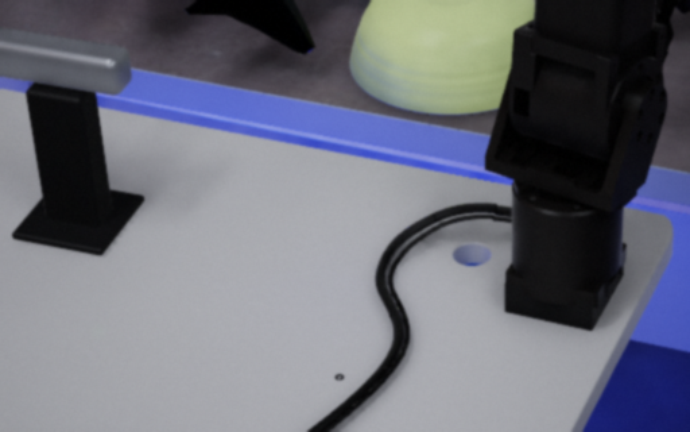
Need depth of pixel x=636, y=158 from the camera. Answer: About 1.22 m from the camera.
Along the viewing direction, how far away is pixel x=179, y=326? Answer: Pixel x=179, y=326 sits about 1.29 m away.
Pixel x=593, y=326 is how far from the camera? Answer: It's about 1.26 m away.
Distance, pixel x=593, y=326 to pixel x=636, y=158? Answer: Approximately 0.10 m.
